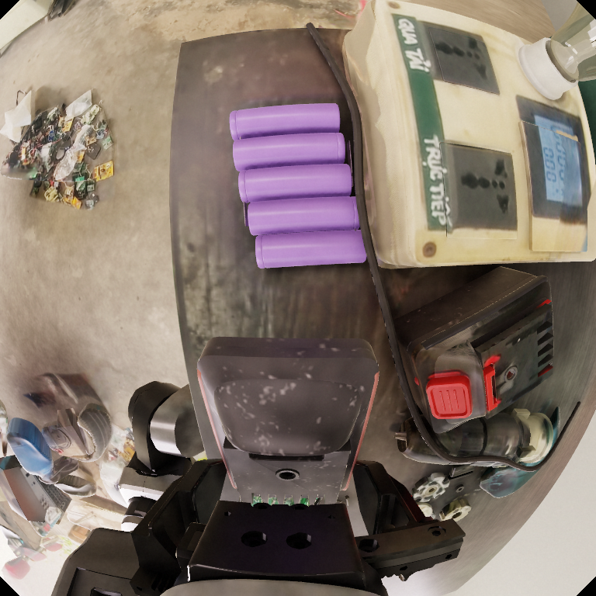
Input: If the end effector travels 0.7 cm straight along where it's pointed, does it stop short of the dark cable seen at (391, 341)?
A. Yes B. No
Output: A. Yes
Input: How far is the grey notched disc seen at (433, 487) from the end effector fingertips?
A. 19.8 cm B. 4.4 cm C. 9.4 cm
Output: A. 19.8 cm
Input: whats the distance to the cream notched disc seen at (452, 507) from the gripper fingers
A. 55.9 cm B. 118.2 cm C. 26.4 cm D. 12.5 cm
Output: C. 26.4 cm
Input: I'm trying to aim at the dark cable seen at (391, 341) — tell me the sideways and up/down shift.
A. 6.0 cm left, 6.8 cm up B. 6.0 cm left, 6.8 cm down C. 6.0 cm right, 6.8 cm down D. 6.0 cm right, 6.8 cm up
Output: D. 6.0 cm right, 6.8 cm up
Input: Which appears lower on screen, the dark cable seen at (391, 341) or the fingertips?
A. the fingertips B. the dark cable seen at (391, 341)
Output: A. the fingertips
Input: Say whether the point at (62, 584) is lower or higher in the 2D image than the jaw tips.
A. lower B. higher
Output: A. lower
